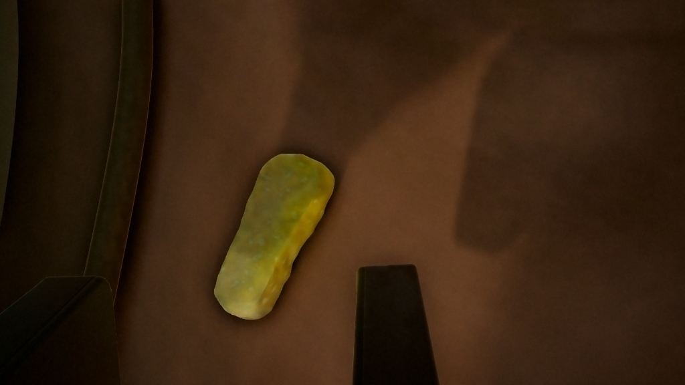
Query: the depth at the brown strip near (107,215)? Reply in plain English.
Result: Estimated at 12.4 cm.
Query: What's the depth to the spot at (570,27)? Reply in plain English.
Result: Looks like 12.5 cm.
Query: Check whether the distance from the camera to the spot at (285,375) exceeds 15 cm. (yes/no)
Result: no
Query: Give me the range from the camera to the spot at (593,307). Reply in plain English.
Result: Depth: 11.0 cm.
Query: At what distance from the camera does the spot at (601,87) appear? Reply in plain English.
Result: Roughly 12.1 cm.
